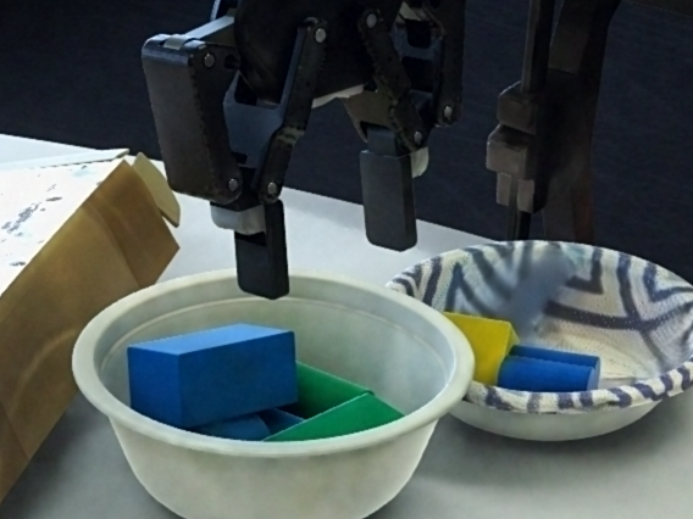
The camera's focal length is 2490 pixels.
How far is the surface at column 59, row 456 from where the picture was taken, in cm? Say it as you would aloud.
One hundred two centimetres

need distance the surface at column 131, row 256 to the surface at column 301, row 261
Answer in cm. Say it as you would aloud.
Thirteen centimetres

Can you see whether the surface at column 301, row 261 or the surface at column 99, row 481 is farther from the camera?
The surface at column 301, row 261

